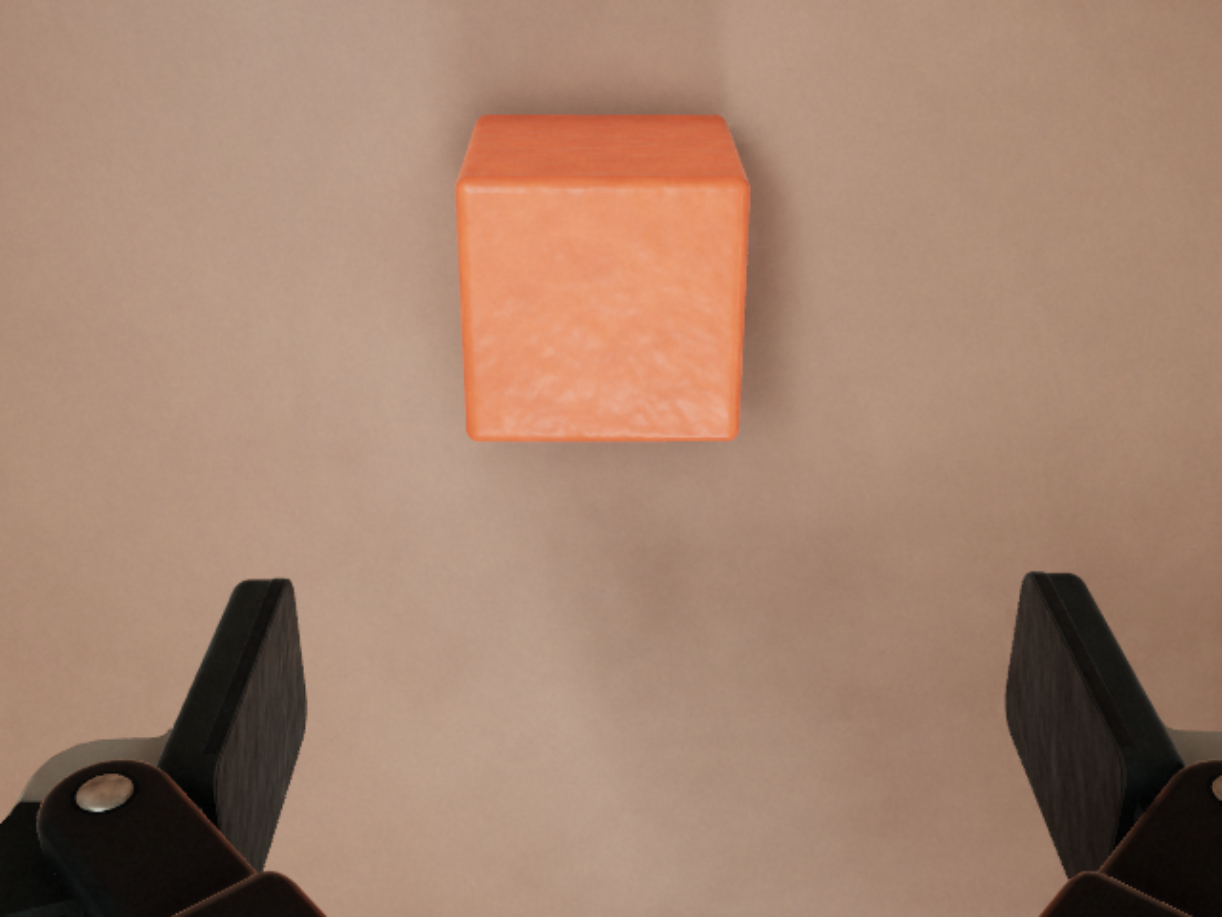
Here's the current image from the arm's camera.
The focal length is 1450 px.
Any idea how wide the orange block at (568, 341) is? Approximately 5.1 cm.
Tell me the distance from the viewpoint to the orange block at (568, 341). Approximately 25.9 cm.
